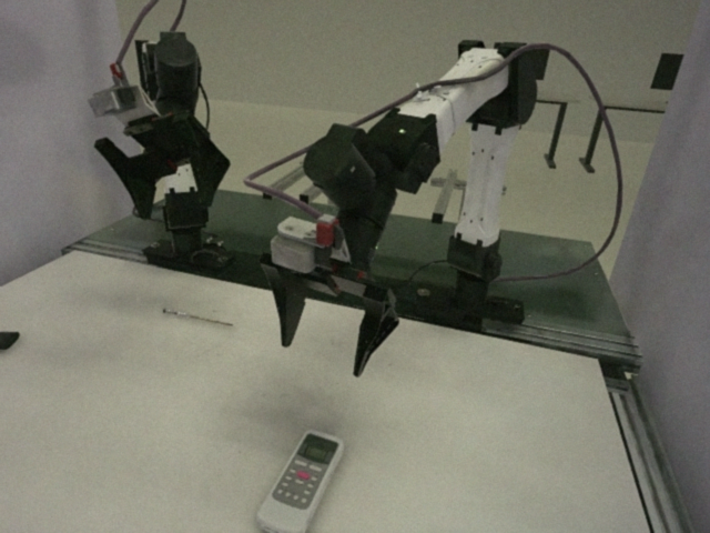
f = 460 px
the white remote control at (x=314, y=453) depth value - 22 in.
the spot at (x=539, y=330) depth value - 34 in.
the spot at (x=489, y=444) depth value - 24 in.
